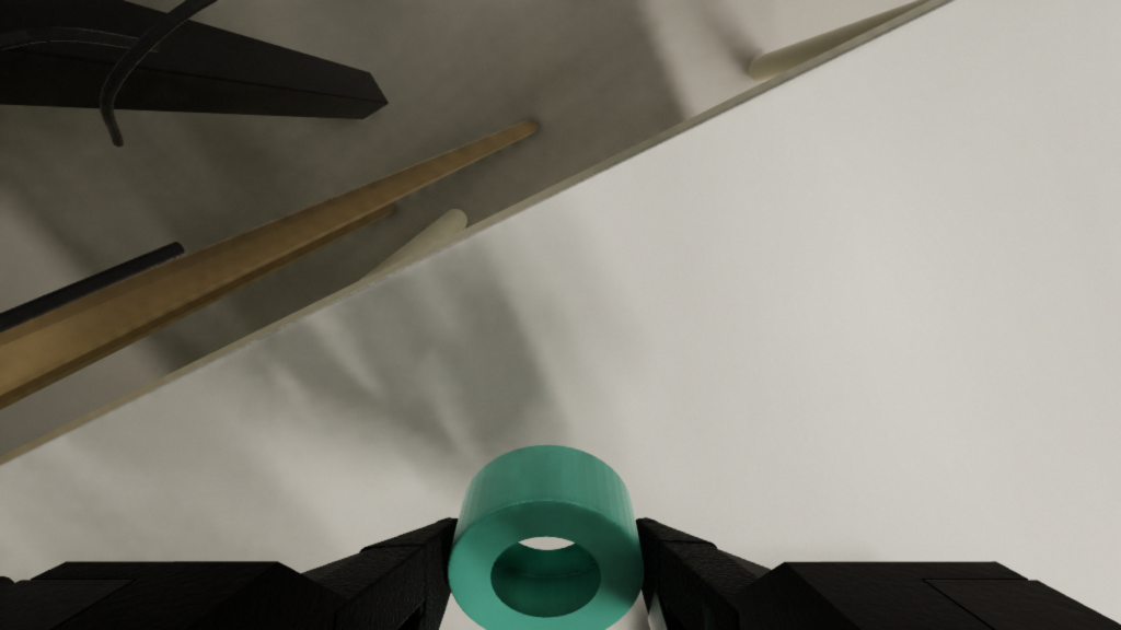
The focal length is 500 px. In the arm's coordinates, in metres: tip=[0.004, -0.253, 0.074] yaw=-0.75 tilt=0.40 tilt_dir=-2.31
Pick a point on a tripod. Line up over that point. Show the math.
Tripod: at (148, 310)
Where the gripper would land: (549, 460)
Gap right in the picture ≈ -0.175 m
Gap up in the picture ≈ 0.025 m
Picture right, in the arm's axes = (cos(yaw), sin(yaw)) = (cos(-0.75), sin(-0.75)) = (0.732, -0.682)
Picture up, in the arm's axes = (-sin(yaw), cos(yaw)) = (0.682, 0.732)
Move = gap right × picture right + gap up × picture up = -0.175 × (0.732, -0.682) + 0.025 × (0.682, 0.732) = (-0.111, 0.138) m
Goal = tip + move = (0.004, -0.253) + (-0.111, 0.138) = (-0.107, -0.115) m
Length of the move = √((-0.111)² + 0.138²) = 0.177 m
Lined up before moving (within 0.02 m)? 0.177 ≥ 0.02, so no
